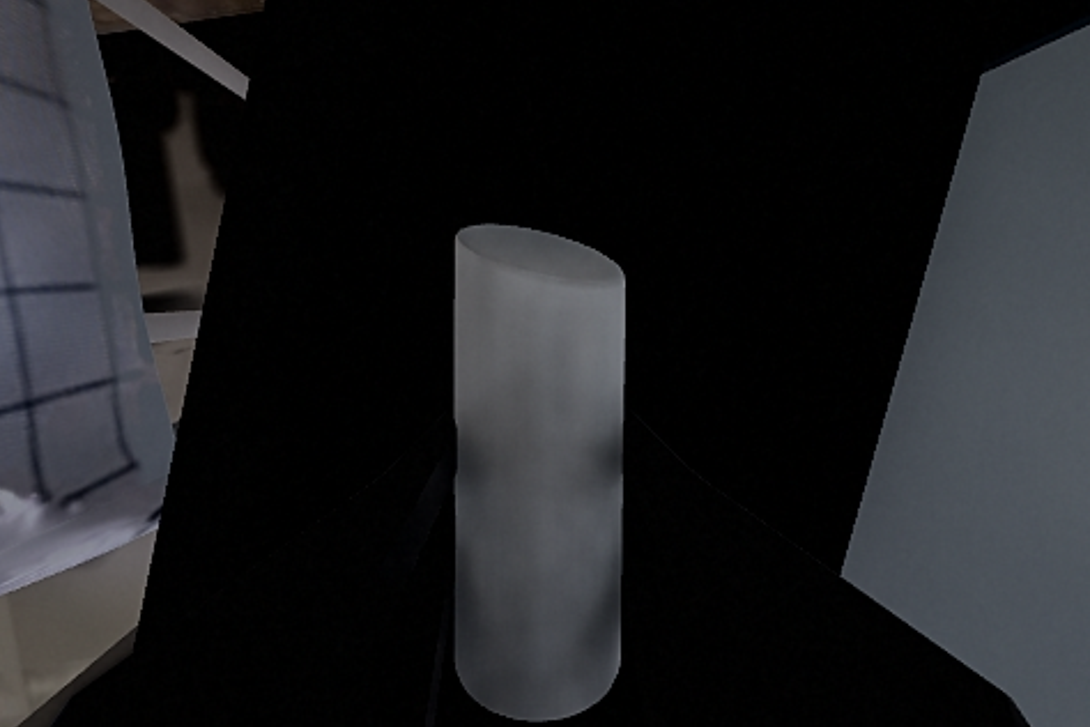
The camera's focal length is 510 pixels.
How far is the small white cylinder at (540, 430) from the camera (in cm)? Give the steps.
True size ≈ 8.9 cm
Endpoints: (540, 230), (540, 722)
Size in pixels = 722 - 230 = 492 px
Distance from the camera = focal length · true size / size in pixels = 510 · 8.9 / 492 = 9.2 cm
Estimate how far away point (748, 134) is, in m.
0.137
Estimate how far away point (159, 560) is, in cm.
9.5
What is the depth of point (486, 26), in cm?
13.5
